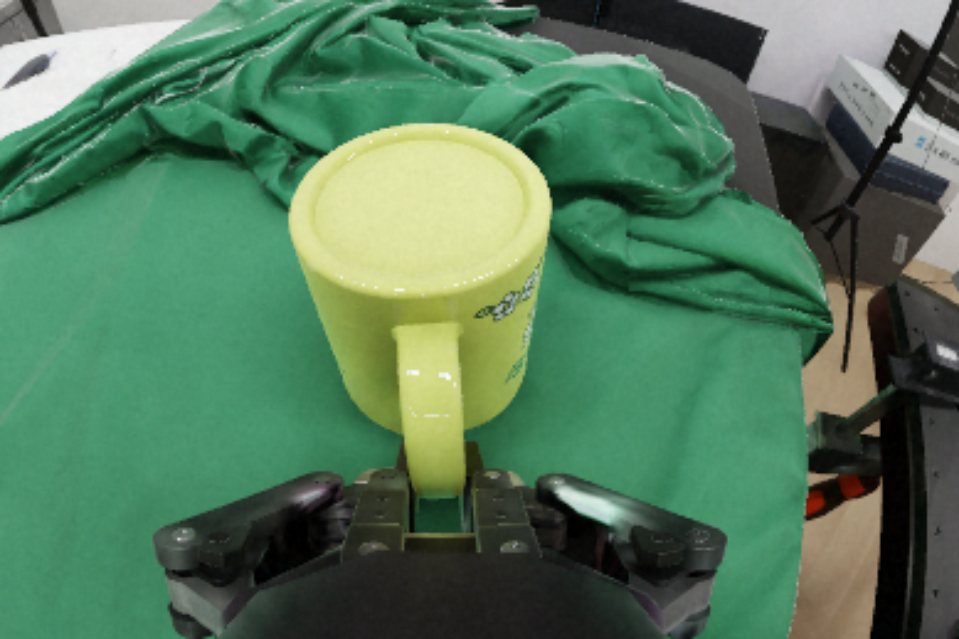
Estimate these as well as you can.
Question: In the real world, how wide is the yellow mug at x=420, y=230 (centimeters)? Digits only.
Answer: 7.5

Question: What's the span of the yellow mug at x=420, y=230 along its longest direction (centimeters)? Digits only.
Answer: 11.8

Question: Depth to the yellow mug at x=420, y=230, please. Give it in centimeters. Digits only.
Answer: 14.5

